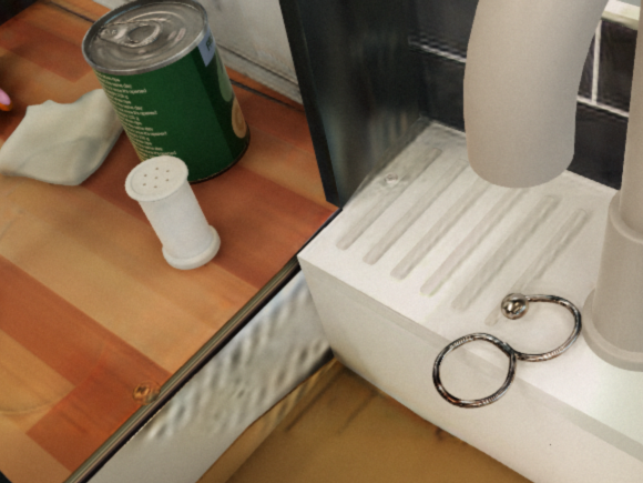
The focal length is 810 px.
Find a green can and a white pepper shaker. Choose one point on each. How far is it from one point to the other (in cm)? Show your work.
Green can: pixel (185, 97), depth ≈ 41.1 cm
White pepper shaker: pixel (180, 247), depth ≈ 40.2 cm
Offset across the image ≈ 7.7 cm
Depth offset = 41.1 - 40.2 = 0.9 cm
Straight-line distance = √(offset across the image² + depth offset²) = √(7.7² + 0.9²) = 7.8 cm
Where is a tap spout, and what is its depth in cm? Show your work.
Location: (524, 113)
Edge pixels: (464, 73), (577, 98)
Size in the image = √((577 - 464)² + (98 - 73)²) = 116 px
True size ≈ 2.6 cm
Depth = focal length · true size / size in the image = 810 · 2.6 / 116 = 18.2 cm
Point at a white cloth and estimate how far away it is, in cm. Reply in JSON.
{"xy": [48, 137], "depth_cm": 48.6}
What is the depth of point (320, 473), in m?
0.447
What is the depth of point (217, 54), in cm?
42.4
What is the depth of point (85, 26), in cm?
56.6
